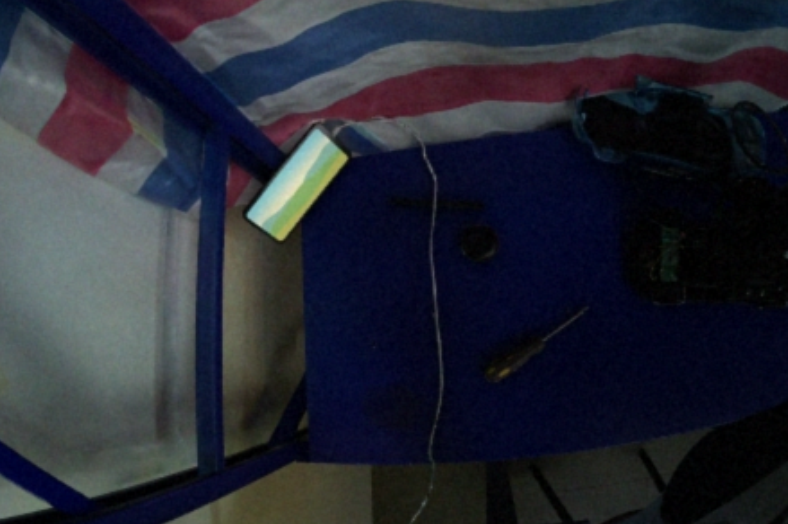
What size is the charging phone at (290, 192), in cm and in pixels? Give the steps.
Real span ~ 16.0 cm
Endpoints: (259, 231), (335, 136)
Span in pixels = sqrt((335 - 259)**2 + (231 - 136)**2) = 122 px
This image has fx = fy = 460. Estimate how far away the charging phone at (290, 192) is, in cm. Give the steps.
Depth = focal length * real span / span in pixels = 460 * 16.0 / 122 = 60.3 cm
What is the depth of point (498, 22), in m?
0.379
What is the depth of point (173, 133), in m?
0.457
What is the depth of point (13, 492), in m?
0.261
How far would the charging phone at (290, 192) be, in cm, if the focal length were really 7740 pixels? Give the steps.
Depth = focal length * real span / span in pixels = 7740 * 16.0 / 122 = 1015.1 cm
